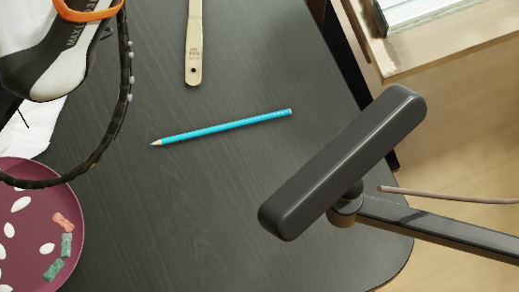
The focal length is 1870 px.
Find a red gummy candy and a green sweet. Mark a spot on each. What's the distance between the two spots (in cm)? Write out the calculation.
Red gummy candy: pixel (59, 219), depth ≈ 220.4 cm
Green sweet: pixel (56, 266), depth ≈ 218.5 cm
Gap in the image plane ≈ 5.4 cm
Depth gap = 220.4 - 218.5 = 1.9 cm
Straight-line distance = √(gap in the image plane² + depth gap²) = √(5.4² + 1.9²) = 5.7 cm
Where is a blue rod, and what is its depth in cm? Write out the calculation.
Pixel: (262, 118)
Opposite edges: (149, 144), (290, 111)
Span in the image = √((290 - 149)² + (144 - 111)²) = 145 px
Physical span ≈ 17.5 cm
Distance = focal length · physical span / span in the image = 1870 · 17.5 / 145 = 225.7 cm
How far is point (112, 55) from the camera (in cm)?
228.2
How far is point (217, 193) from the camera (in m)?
2.224
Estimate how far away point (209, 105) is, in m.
2.261
